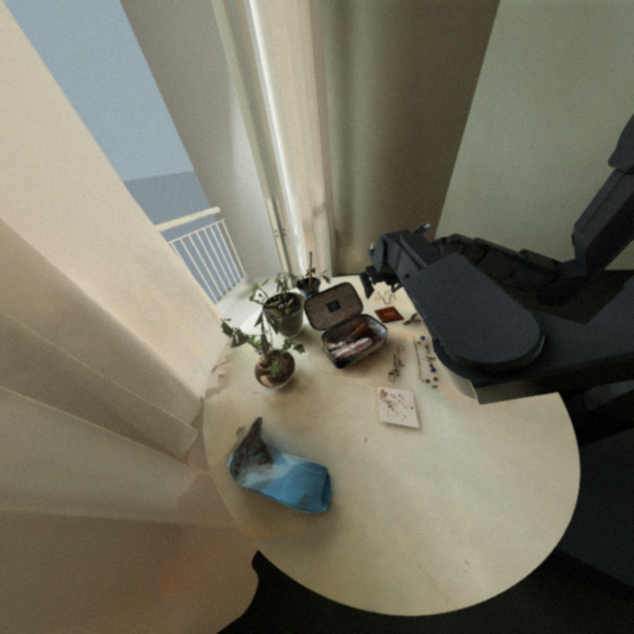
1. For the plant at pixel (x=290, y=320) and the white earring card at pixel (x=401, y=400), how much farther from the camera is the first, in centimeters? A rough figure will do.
Approximately 14 cm.
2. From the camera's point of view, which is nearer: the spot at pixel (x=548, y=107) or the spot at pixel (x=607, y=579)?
The spot at pixel (x=607, y=579).
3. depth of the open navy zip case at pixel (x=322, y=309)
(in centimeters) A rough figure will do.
Approximately 60 cm.
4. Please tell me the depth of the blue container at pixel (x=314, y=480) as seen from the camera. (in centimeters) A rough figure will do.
Approximately 30 cm.
